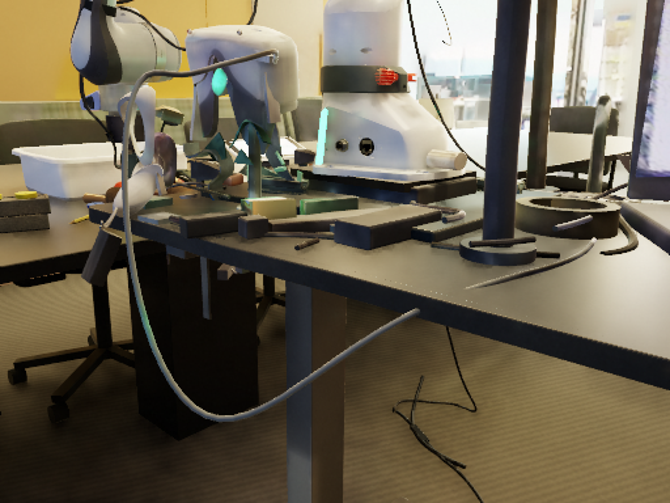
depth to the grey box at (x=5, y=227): 1.07 m
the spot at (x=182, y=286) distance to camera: 1.66 m
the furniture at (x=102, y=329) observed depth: 2.06 m
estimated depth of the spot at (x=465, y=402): 1.98 m
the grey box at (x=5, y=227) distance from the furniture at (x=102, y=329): 1.05 m
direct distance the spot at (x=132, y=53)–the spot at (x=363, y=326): 1.80 m
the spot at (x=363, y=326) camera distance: 2.60 m
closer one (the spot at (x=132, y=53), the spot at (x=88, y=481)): the spot at (x=132, y=53)
